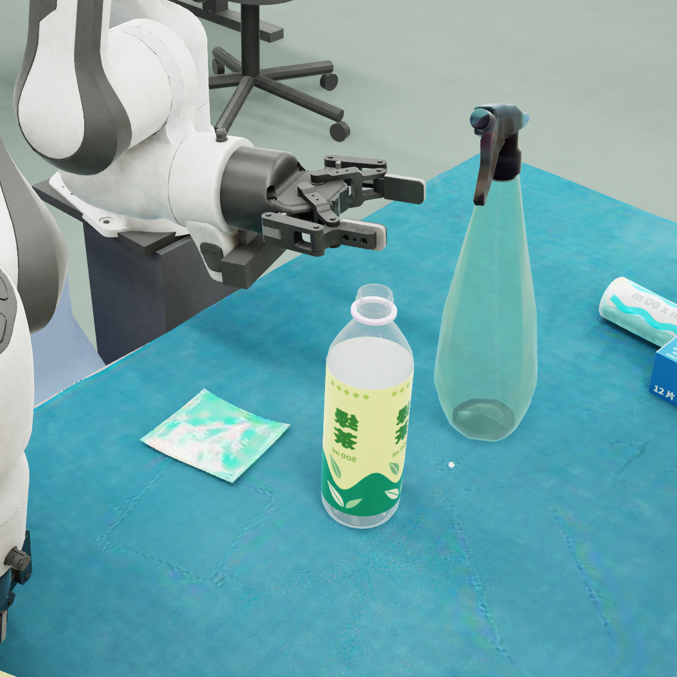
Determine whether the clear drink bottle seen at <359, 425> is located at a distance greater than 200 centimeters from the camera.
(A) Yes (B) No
(B)
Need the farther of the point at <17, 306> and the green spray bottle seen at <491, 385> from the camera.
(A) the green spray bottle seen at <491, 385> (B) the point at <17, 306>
(A)
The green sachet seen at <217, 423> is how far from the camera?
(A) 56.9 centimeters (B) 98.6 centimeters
(B)
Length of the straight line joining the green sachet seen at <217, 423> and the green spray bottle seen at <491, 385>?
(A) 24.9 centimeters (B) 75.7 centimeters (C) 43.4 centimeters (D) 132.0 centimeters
(A)
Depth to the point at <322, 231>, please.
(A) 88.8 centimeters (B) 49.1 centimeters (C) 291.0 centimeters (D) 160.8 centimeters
(A)
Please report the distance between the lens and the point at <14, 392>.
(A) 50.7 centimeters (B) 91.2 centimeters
(A)
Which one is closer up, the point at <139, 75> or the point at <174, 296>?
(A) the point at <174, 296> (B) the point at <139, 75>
(B)
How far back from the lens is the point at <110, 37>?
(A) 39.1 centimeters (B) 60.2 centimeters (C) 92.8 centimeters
(C)
